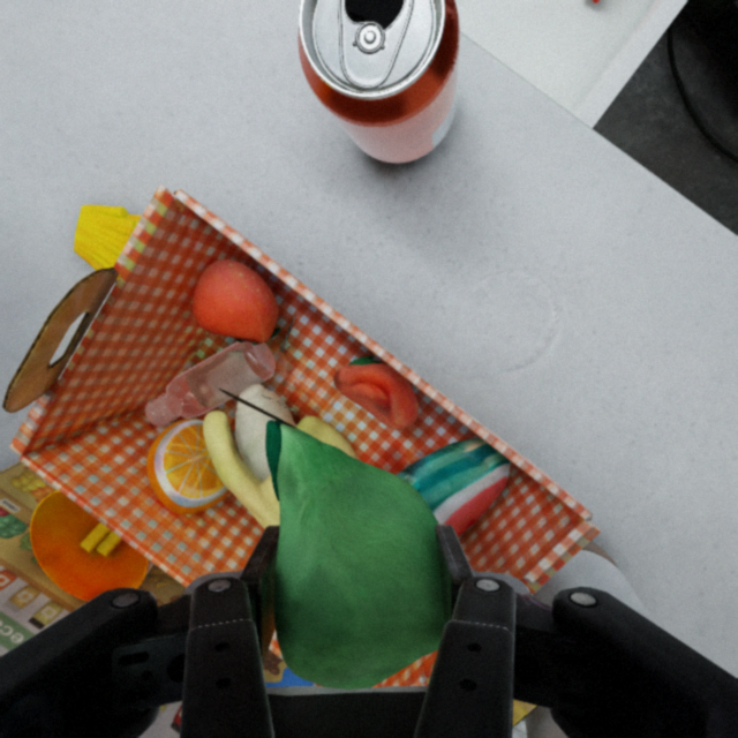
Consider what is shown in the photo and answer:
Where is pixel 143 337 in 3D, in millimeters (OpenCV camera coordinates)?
(-130, -18, 290)

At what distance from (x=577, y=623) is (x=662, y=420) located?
0.872 ft

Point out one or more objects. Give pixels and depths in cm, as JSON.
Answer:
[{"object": "small pink bottle", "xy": [190, 399], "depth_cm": 32.6}, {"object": "green toy", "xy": [364, 552], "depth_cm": 13.2}, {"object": "red plush strawberry", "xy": [364, 386], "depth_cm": 27.8}]

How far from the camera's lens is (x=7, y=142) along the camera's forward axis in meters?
0.34

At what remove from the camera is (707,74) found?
3.300 feet

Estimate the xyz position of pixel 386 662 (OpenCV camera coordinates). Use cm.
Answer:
(0.5, 7.6, 13.0)

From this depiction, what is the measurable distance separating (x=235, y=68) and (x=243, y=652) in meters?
0.33

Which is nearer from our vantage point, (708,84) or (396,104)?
(396,104)

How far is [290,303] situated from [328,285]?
28mm

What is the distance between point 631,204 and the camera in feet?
0.97

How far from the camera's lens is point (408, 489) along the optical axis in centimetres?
16.2

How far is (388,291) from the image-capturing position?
0.33 metres

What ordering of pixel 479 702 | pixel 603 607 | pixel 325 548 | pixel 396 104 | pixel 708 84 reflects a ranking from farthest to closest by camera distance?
pixel 708 84 → pixel 396 104 → pixel 325 548 → pixel 603 607 → pixel 479 702

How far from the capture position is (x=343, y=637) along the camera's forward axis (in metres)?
0.12

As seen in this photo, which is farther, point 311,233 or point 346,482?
point 311,233

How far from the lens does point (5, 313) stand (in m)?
0.37

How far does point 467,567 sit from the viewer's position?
0.408ft

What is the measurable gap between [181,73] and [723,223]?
1147 mm
